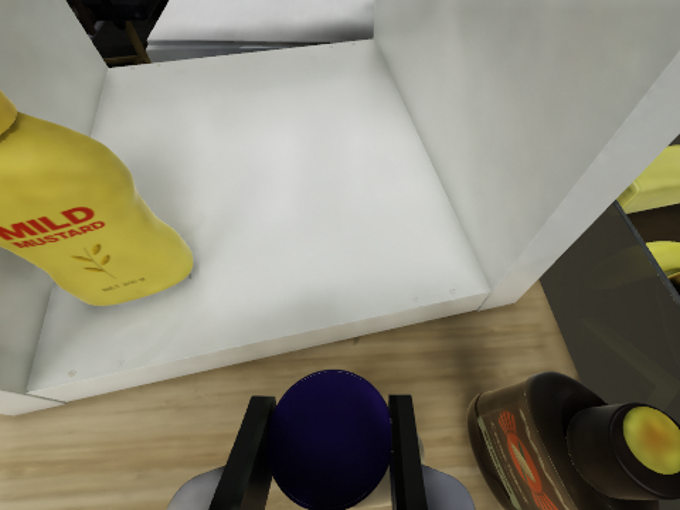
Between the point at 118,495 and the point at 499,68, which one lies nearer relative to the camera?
the point at 499,68

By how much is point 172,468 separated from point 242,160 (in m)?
0.265

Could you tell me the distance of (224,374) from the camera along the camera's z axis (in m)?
0.285

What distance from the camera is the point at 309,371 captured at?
28.1 cm

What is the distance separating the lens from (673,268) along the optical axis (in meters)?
0.279

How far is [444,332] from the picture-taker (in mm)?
291

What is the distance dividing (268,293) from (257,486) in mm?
184

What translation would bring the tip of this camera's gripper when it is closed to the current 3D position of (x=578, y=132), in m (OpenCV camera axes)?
(0.112, -0.111, 0.031)

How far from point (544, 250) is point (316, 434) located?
188 mm

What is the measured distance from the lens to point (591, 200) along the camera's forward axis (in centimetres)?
17.4

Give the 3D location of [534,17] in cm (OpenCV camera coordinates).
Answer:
(9.8, -11.9, 16.6)

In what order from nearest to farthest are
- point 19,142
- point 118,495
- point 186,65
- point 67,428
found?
point 19,142, point 118,495, point 67,428, point 186,65

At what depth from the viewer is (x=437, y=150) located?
0.321 metres

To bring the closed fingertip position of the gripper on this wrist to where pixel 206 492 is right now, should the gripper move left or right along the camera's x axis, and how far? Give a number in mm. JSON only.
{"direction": "left", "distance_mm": 32}

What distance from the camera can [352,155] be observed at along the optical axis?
35.1cm

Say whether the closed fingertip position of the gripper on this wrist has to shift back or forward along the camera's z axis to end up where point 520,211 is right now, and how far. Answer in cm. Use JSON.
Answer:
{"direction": "forward", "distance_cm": 8.6}

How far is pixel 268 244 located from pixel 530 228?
0.661 feet

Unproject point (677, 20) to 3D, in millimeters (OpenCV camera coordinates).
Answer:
(110, -76, 104)

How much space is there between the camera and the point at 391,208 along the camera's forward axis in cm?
31.3

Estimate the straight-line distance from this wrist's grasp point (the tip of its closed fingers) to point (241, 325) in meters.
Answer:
0.159

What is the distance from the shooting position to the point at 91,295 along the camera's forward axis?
25.4 centimetres

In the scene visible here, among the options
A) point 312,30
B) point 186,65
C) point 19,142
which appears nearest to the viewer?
point 19,142

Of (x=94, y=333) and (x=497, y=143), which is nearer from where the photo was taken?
(x=497, y=143)

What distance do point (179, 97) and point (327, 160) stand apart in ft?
0.663

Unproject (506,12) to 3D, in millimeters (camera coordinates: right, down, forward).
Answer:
(94, -136, 186)

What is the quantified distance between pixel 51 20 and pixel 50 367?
32.9cm

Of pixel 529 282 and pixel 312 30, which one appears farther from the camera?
pixel 312 30
